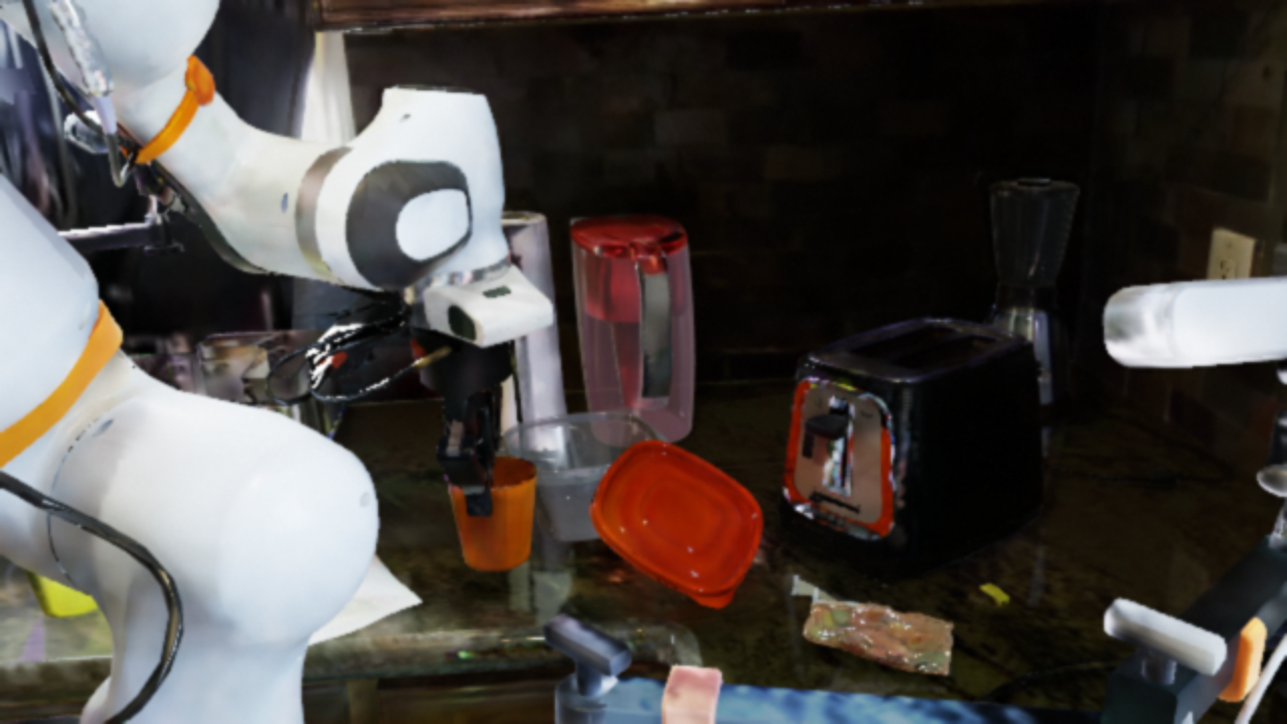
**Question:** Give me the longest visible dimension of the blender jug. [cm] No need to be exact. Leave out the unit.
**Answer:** 13

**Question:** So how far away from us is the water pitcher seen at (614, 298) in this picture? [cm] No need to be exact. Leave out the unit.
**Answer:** 120

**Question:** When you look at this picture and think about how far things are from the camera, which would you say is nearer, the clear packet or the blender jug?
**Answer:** clear packet

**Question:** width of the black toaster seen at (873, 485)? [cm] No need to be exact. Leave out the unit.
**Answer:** 25

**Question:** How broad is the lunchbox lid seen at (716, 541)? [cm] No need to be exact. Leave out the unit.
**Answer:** 16

